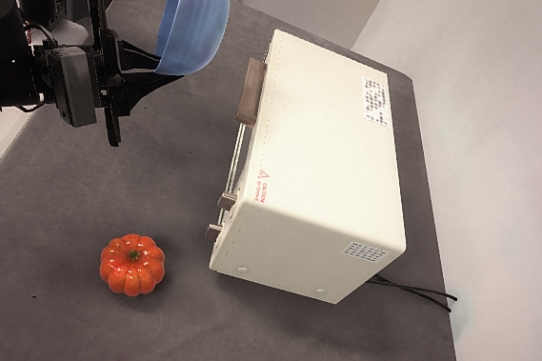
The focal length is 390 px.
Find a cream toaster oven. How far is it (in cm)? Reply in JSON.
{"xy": [308, 200], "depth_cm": 44.1}
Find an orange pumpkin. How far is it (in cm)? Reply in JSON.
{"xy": [130, 268], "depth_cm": 49.0}
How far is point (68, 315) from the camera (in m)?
0.488
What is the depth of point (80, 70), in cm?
34.3
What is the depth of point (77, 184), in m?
0.588
